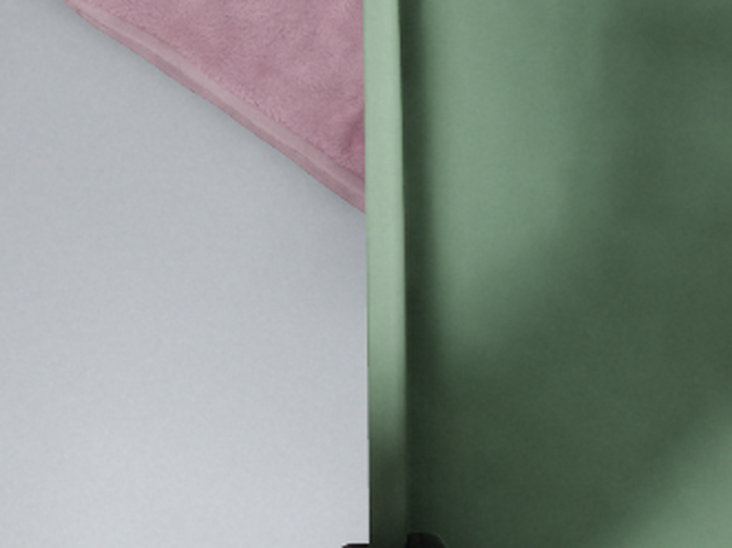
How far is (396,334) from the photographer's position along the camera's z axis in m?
0.109

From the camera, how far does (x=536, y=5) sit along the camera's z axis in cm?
14.9

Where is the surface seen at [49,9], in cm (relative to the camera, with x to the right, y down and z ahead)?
(-13.8, -11.8, 31.4)

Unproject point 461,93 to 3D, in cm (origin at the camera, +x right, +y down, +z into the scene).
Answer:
(1.7, -3.2, 13.6)

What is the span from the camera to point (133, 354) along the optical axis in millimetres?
304

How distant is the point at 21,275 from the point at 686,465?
263 millimetres

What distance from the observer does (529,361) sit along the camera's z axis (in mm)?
139

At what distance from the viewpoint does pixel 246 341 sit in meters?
0.304

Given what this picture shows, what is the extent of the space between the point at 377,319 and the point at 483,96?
5.2 centimetres

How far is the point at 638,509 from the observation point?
153mm

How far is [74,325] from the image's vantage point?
0.304 meters

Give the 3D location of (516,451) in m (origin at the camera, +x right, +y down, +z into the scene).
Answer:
(0.027, 0.032, 0.136)

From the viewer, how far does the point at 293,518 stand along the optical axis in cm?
29.9

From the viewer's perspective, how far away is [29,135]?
12.20 inches
